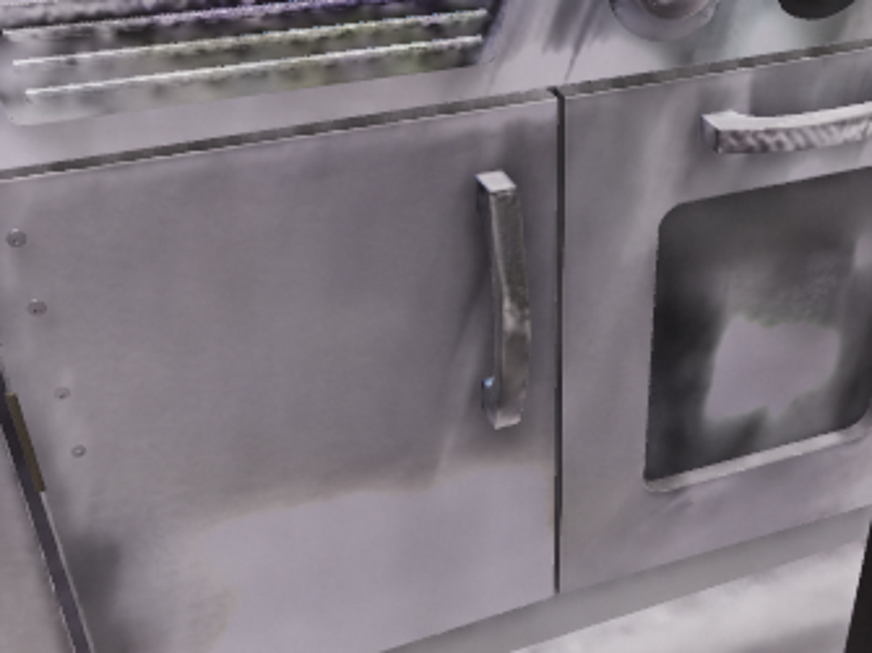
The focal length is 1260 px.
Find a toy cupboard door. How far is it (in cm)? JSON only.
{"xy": [261, 503], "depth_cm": 57.7}
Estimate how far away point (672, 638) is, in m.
0.737
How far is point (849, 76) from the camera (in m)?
0.579
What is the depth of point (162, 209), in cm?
47.7
